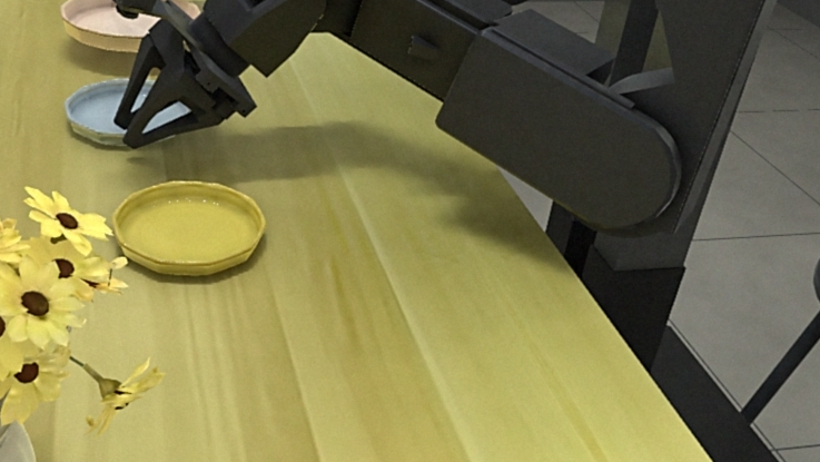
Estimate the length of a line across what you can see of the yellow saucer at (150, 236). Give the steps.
Physical size ≈ 10.8 cm
Edges: (113, 228), (264, 228)
Size in pixels = 264 - 113 = 151 px
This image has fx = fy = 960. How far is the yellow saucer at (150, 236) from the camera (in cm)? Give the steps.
Depth = focal length · physical size / size in pixels = 960 · 10.8 / 151 = 68.7 cm
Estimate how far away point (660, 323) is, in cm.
100.0
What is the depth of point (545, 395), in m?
0.570
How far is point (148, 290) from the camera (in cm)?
63.6
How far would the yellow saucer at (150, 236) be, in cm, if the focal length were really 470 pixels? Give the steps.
Depth = focal length · physical size / size in pixels = 470 · 10.8 / 151 = 33.6 cm
